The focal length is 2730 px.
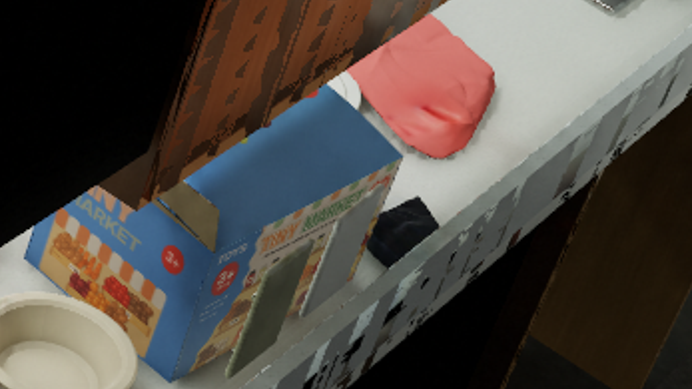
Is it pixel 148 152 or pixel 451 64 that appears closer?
pixel 148 152

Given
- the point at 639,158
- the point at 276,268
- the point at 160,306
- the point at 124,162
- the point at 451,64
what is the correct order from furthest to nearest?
the point at 639,158, the point at 451,64, the point at 160,306, the point at 276,268, the point at 124,162

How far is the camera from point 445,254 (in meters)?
2.675

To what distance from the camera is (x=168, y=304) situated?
8.165 ft

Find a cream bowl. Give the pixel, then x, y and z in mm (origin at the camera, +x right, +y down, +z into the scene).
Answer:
[70, 368], at (-250, 158, 2497)

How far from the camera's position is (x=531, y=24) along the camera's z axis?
320.6 centimetres

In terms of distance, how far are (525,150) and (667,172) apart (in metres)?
0.983

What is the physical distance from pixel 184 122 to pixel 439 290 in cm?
91.9

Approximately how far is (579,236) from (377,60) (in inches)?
44.92

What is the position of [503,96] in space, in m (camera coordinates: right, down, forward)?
(0.177, -0.110, 3.068)

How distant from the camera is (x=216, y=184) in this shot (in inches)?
98.03

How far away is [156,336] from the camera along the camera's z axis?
2512 mm

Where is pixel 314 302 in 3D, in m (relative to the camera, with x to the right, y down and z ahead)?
(-0.028, 0.093, 2.368)

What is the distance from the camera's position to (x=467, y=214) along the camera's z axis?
2.705 m

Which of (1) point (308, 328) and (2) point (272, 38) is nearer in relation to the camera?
(2) point (272, 38)

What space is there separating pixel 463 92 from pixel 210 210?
659 mm

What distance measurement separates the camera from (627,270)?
404.8cm

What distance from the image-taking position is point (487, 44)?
3143 millimetres
